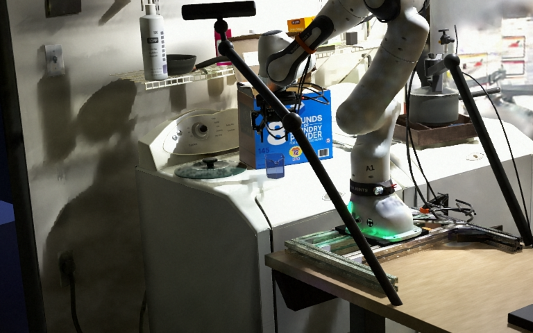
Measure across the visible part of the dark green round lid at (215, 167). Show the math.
Physical size ≈ 24.4 cm
Opposite edges: (174, 170), (246, 165)
Apparent size = sqrt((246 - 174)^2 + (170 - 165)^2) = 72 px
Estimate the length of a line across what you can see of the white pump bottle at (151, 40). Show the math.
Physical size ≈ 7.9 cm
Opposite edges: (141, 41), (165, 39)
Apparent size = sqrt((165 - 141)^2 + (41 - 39)^2) = 24 px
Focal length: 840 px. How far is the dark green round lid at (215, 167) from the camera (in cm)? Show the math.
Distance from the camera = focal length * physical size / apparent size = 840 * 24.4 / 72 = 284.7 cm
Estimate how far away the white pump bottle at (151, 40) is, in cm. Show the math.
Distance from the camera = focal length * physical size / apparent size = 840 * 7.9 / 24 = 276.5 cm
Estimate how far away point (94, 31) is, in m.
3.033
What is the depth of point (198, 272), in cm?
277.5
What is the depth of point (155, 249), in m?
2.979
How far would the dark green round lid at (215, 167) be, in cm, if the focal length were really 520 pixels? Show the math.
Distance from the camera = focal length * physical size / apparent size = 520 * 24.4 / 72 = 176.2 cm
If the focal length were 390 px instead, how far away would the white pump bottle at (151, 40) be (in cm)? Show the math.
Distance from the camera = focal length * physical size / apparent size = 390 * 7.9 / 24 = 128.4 cm
